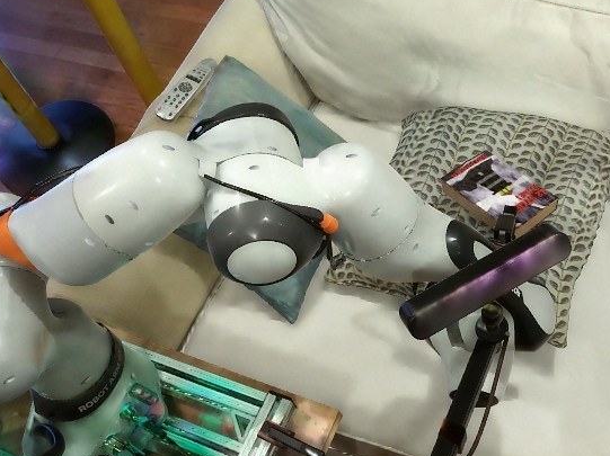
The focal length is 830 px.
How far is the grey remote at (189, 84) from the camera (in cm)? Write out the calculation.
Actual size ≈ 17.0 cm
Edge pixels: (160, 119), (213, 58)
Apparent size = sqrt((213 - 160)^2 + (119 - 58)^2) = 81 px
Distance = focal length * actual size / apparent size = 830 * 17.0 / 81 = 174.2 cm
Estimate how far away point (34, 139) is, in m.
2.509
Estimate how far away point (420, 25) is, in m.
1.610
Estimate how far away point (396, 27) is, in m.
1.639
